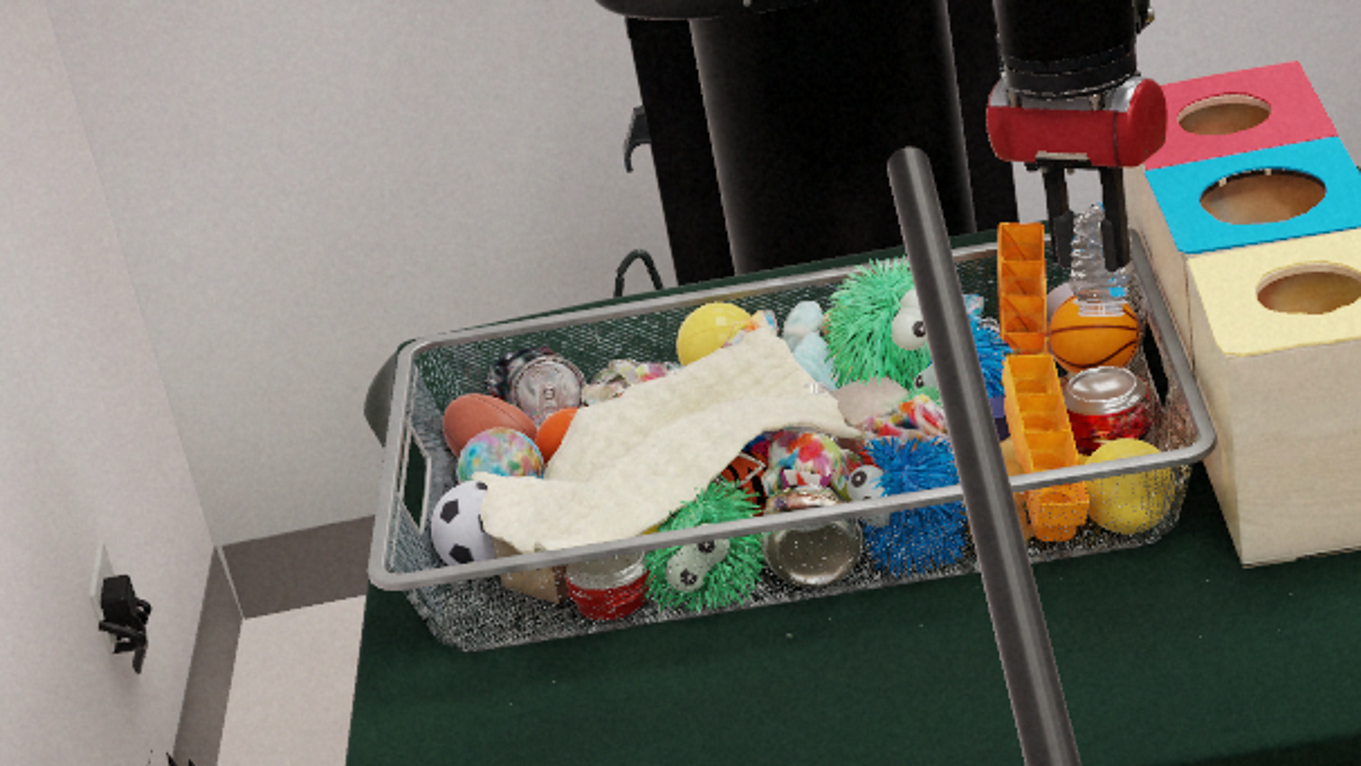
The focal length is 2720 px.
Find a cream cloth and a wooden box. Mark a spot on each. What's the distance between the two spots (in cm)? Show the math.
Cream cloth: pixel (650, 443), depth ≈ 172.7 cm
Wooden box: pixel (1330, 385), depth ≈ 158.6 cm
Difference in the image plane ≈ 40.0 cm
Depth difference = 172.7 - 158.6 = 14.1 cm
Total distance = √(difference in the image plane² + depth difference²) = √(40.0² + 14.1²) = 42.4 cm
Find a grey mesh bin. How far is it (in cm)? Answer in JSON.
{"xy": [441, 461], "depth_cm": 193.2}
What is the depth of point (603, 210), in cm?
299.4
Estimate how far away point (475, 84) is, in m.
2.91
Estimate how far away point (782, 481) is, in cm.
172.0
